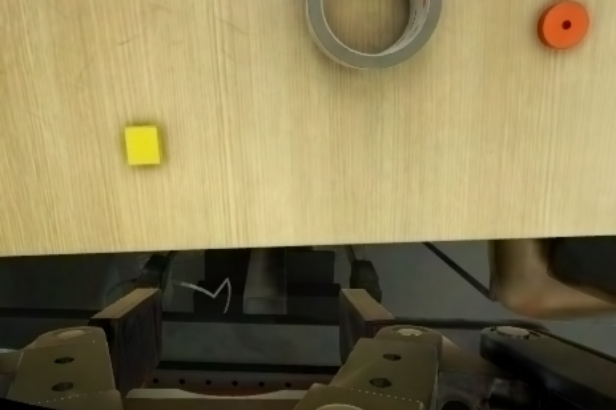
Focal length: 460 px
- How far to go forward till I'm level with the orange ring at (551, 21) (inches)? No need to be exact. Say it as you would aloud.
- Nine inches
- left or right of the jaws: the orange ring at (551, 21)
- Right
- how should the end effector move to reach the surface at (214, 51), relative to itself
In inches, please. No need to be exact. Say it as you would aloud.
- Left: two inches, up: six inches, forward: nine inches
